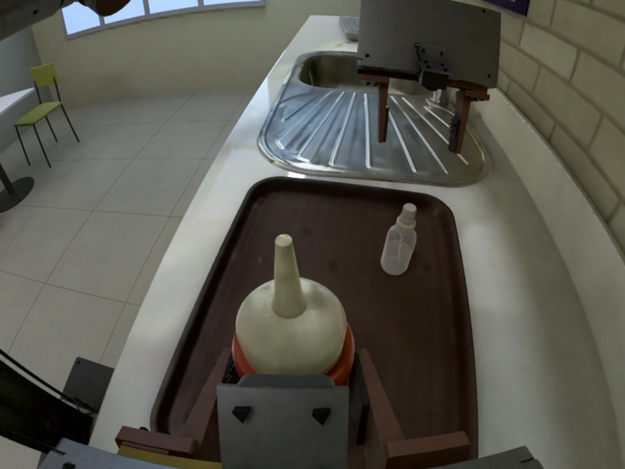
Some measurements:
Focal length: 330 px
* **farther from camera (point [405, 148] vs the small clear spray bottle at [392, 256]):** Point [405, 148].
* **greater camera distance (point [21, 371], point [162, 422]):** Point [21, 371].
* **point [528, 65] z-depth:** 51 cm.
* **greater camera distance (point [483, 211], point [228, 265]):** Point [483, 211].
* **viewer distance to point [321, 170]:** 56 cm.
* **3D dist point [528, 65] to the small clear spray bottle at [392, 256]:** 52 cm.
